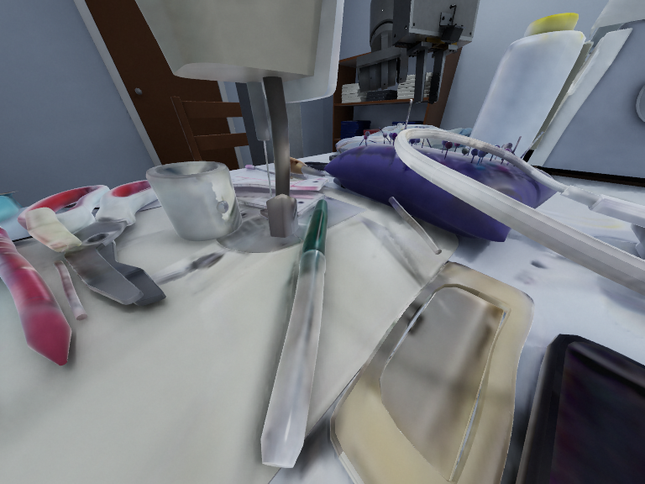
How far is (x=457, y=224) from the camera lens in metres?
0.091

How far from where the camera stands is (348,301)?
0.069m

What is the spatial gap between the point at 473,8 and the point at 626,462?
2.036ft

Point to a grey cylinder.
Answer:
(196, 218)

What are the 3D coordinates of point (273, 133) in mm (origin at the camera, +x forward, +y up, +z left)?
(84, 49, 22)

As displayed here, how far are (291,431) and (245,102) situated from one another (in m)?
0.754

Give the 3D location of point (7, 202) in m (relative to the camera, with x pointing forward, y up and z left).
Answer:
(0.136, 0.028, 0.228)

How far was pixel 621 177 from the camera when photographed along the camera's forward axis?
6.93 inches

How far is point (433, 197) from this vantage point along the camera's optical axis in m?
0.098

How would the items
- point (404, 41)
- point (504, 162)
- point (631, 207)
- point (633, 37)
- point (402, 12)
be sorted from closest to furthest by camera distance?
point (631, 207) < point (504, 162) < point (633, 37) < point (402, 12) < point (404, 41)

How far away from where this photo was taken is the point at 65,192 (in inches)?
5.68

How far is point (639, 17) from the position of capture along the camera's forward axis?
0.135 meters

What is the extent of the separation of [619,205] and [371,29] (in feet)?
2.859

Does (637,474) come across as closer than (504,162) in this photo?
Yes

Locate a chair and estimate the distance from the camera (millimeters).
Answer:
[180,107], 917 millimeters

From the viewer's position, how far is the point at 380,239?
102 millimetres

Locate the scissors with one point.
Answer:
[105, 265]

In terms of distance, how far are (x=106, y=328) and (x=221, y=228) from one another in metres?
0.057

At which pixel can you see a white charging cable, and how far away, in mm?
[518,219], 27 mm

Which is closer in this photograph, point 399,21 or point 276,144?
point 276,144

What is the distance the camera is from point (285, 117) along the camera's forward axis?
81 millimetres
